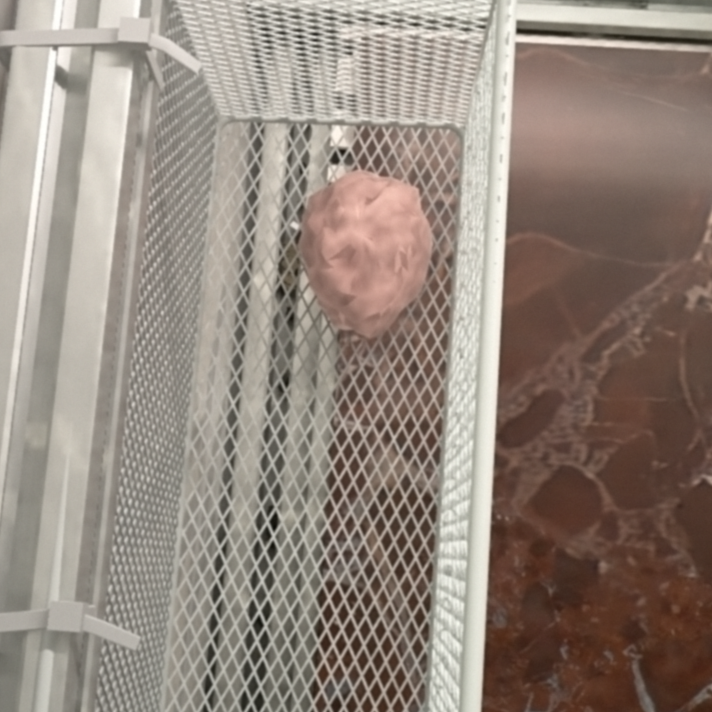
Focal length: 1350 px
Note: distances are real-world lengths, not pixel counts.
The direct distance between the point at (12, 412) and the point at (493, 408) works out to 10.7 centimetres.
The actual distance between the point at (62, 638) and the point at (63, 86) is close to 12.8 centimetres.
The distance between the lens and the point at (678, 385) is 66.0 centimetres.
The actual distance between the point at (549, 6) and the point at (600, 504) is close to 25.9 centimetres.
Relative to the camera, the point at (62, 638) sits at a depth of 29.5 centimetres.
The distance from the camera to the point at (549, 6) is 69.8 centimetres.
